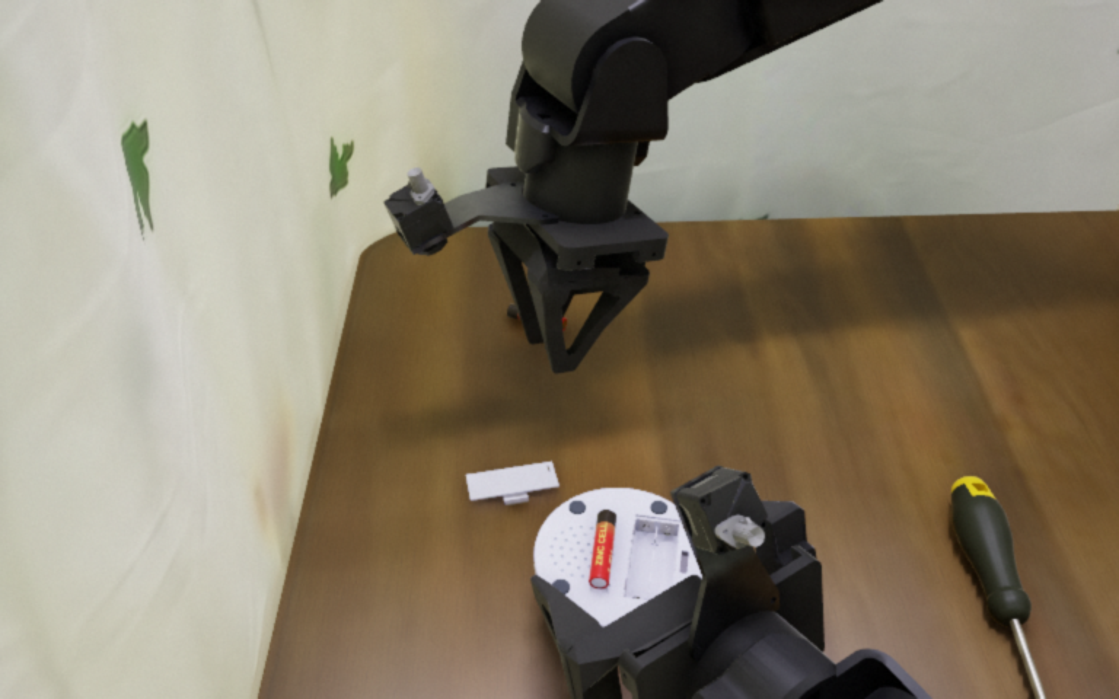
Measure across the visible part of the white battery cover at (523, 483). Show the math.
True size ≈ 5.2 cm
Endpoints: (469, 492), (556, 479)
Apparent size = sqrt((556 - 469)^2 + (492 - 479)^2) = 88 px
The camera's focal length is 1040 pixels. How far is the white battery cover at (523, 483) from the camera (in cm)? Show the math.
Depth = focal length * true size / apparent size = 1040 * 5.2 / 88 = 61.5 cm
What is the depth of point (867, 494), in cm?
61.2
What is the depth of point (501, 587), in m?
0.566
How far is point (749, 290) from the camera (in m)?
0.768
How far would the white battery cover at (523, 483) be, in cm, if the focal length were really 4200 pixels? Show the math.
Depth = focal length * true size / apparent size = 4200 * 5.2 / 88 = 248.2 cm
